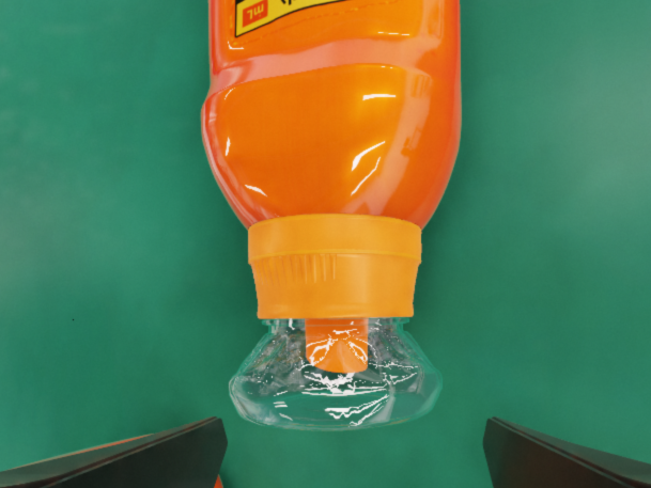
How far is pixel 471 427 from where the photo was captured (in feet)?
0.492

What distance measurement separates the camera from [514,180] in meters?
0.158

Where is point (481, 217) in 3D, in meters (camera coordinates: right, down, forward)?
(0.059, -0.010, 0.161)

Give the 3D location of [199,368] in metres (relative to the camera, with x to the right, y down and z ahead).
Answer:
(-0.055, 0.056, 0.198)

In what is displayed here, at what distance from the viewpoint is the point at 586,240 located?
0.145 m

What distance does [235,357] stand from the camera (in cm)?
19.2

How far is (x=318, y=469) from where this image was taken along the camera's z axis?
0.170 metres

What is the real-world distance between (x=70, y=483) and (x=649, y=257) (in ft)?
0.542

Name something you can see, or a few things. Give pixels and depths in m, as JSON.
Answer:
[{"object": "clear cap", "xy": [270, 384], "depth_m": 0.113}]

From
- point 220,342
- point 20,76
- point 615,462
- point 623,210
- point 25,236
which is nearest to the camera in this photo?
point 615,462

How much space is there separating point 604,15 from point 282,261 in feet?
0.483

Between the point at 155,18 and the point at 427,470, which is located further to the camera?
the point at 155,18

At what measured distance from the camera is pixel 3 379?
243 mm

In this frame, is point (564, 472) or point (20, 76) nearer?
point (564, 472)

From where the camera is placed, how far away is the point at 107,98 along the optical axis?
0.805 feet

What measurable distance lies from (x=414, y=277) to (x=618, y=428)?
0.086m

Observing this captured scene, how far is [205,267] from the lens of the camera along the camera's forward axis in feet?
0.674

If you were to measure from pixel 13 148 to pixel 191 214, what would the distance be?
12.9 centimetres
